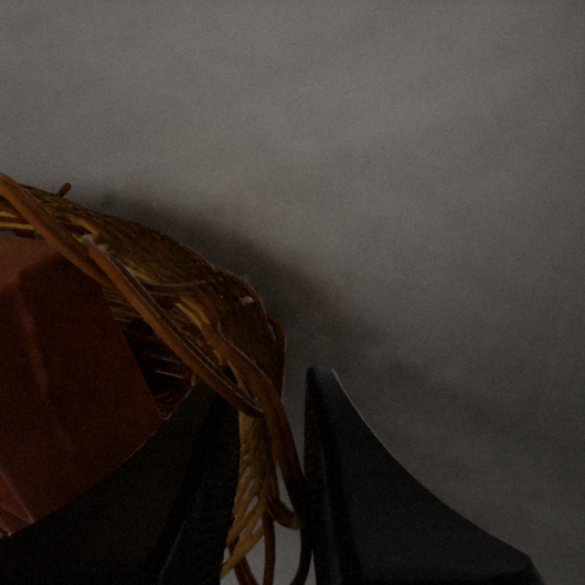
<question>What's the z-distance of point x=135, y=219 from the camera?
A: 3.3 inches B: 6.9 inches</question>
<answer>B</answer>
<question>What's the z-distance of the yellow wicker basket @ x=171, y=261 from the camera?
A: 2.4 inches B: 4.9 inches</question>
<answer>B</answer>
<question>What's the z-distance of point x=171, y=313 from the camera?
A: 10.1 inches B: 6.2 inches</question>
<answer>B</answer>
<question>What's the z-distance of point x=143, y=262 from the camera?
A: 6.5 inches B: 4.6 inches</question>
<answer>B</answer>
